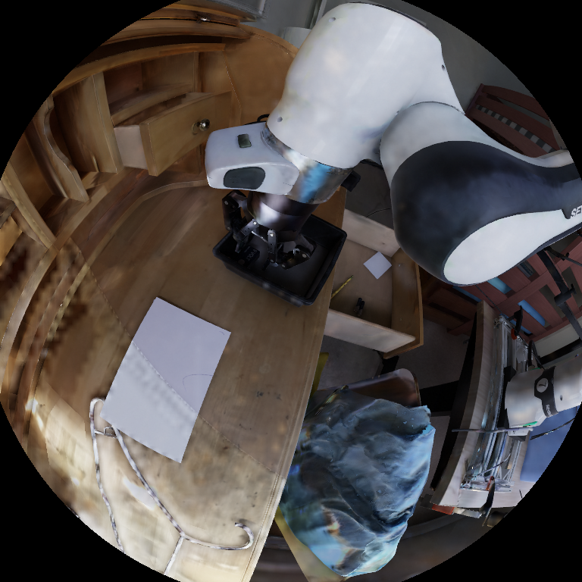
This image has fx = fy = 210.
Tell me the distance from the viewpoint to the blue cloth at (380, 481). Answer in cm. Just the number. 19.2
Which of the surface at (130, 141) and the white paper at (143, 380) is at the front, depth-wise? surface at (130, 141)
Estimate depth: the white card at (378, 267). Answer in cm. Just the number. 62.3
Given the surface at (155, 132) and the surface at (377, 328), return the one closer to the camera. surface at (155, 132)
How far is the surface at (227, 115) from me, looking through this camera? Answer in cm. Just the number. 29.3
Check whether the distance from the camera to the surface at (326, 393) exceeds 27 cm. yes
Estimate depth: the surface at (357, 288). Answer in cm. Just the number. 57.3
